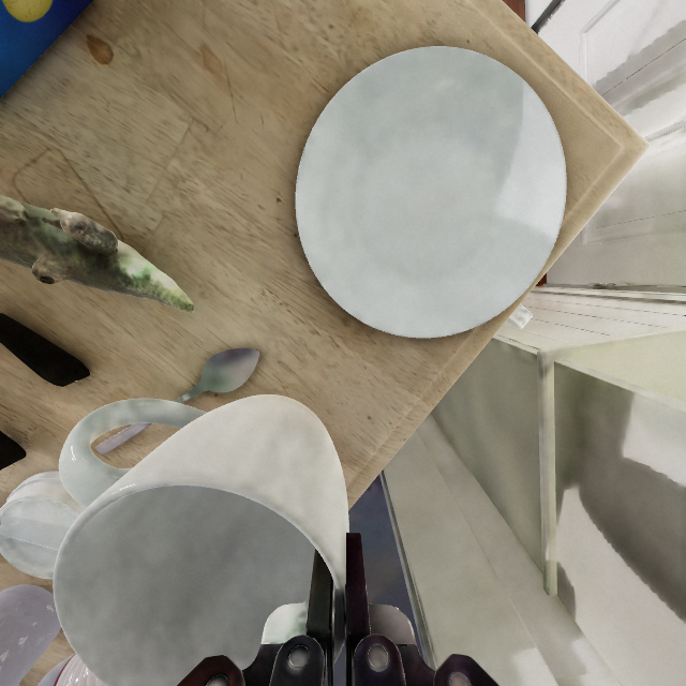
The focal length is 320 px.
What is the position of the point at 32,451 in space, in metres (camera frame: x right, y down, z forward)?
(-0.246, 0.086, 0.252)

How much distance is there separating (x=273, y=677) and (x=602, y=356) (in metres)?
0.374

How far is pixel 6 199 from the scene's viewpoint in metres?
0.165

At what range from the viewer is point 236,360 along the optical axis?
0.781 ft

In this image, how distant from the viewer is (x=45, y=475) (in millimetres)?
253

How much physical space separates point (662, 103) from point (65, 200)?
1.054 meters

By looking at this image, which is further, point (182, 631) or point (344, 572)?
point (182, 631)

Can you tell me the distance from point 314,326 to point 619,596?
35.3 cm

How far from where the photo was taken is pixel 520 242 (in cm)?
21.5

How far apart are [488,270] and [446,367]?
2.99 inches

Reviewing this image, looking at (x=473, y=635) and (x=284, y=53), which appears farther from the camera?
(x=473, y=635)

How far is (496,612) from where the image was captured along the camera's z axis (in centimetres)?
38.0

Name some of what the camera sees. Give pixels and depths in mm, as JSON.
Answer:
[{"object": "white plate", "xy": [421, 247], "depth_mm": 221}, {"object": "metal spoon", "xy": [227, 375], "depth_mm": 241}, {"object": "black handled utensil", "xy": [54, 372], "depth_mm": 215}]

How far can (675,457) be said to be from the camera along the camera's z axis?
209 mm

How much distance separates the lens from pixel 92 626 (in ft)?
0.355

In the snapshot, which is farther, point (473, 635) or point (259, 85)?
point (473, 635)

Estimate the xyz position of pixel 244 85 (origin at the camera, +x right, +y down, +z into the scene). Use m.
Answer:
(-0.062, -0.164, 0.202)

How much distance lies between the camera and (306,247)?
0.676ft
